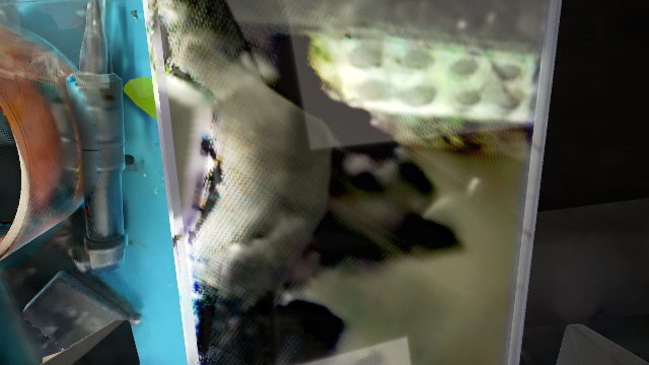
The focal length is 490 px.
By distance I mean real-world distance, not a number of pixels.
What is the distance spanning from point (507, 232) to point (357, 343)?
1.52 inches

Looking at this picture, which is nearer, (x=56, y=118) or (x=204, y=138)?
(x=204, y=138)

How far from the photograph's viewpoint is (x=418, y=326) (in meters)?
0.10

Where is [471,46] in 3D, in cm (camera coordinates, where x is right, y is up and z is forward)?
(2.6, 2.4, 8.6)

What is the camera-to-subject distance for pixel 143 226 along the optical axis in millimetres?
201

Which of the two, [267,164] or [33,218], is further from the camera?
[33,218]

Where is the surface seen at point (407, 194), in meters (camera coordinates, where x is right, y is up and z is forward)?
(0.016, -0.002, 0.094)

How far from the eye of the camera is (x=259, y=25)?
85 mm

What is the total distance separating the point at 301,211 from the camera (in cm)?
9.5

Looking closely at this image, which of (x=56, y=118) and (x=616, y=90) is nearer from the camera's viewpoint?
(x=56, y=118)

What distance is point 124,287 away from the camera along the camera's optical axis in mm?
209

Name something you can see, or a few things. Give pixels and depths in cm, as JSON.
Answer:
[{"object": "blue-grey cylinder", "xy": [103, 178], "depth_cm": 18.0}, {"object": "orange tape roll", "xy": [28, 108], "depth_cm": 14.8}]

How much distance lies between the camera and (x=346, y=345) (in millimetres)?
104

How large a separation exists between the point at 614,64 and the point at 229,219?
757 millimetres

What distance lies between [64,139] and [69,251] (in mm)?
64

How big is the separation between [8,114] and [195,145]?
0.09m

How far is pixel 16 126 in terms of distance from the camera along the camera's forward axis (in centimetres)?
14.3

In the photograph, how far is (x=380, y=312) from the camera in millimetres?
102
